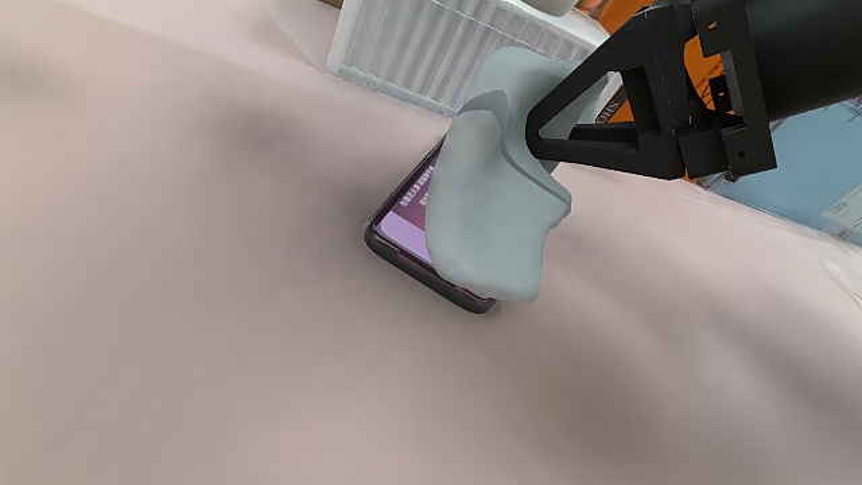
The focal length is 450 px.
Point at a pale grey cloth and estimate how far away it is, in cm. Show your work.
Location: (493, 201)
Endpoints: (478, 293), (532, 51)
Span in pixels = √((532 - 478)² + (293 - 51)²) = 248 px
Physical span ≈ 11.1 cm
Distance = focal length × physical span / span in pixels = 450 × 11.1 / 248 = 20.1 cm
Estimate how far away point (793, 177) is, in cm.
50.6
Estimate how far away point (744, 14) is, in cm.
14.0
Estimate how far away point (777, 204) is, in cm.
53.4
